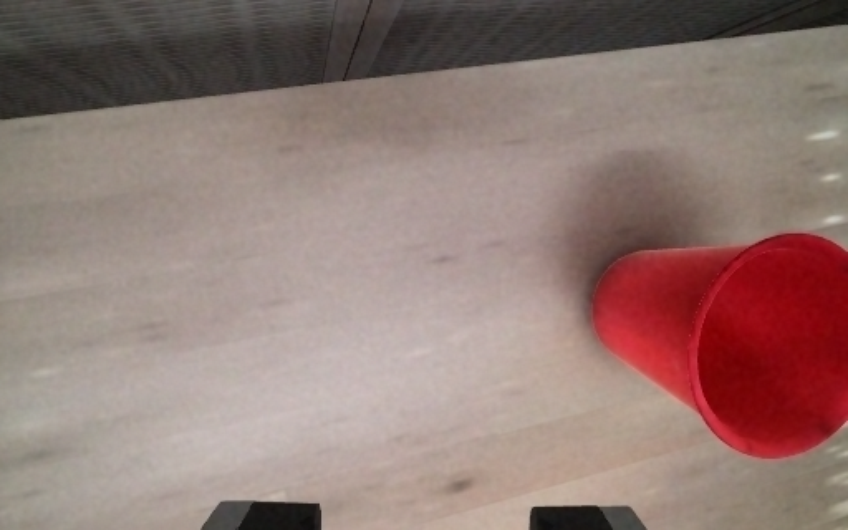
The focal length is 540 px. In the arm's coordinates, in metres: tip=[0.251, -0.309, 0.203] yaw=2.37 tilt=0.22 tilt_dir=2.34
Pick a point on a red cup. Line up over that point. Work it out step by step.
Red cup: at (775, 330)
Spot straight below the gripper: (346, 333)
Error right in the picture ≈ 0.169 m
Error up in the picture ≈ 0.005 m
Picture right, in the arm's axes = (cos(yaw), sin(yaw)) = (cos(2.37), sin(2.37)) = (-0.717, 0.697)
Picture up, in the arm's axes = (-sin(yaw), cos(yaw)) = (-0.697, -0.717)
Move = error right × picture right + error up × picture up = 0.169 × (-0.717, 0.697) + 0.005 × (-0.697, -0.717) = (-0.125, 0.114) m
Goal = tip + move = (0.251, -0.309) + (-0.125, 0.114) = (0.126, -0.195) m
Length of the move = √((-0.125)² + 0.114²) = 0.169 m
Already lined up (within 0.02 m)? 0.169 ≥ 0.02, so no
